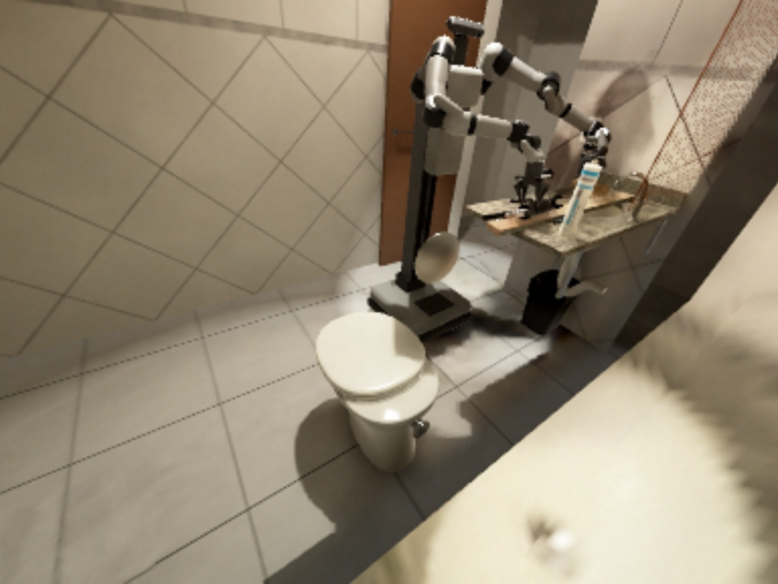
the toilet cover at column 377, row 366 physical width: 0.39 m
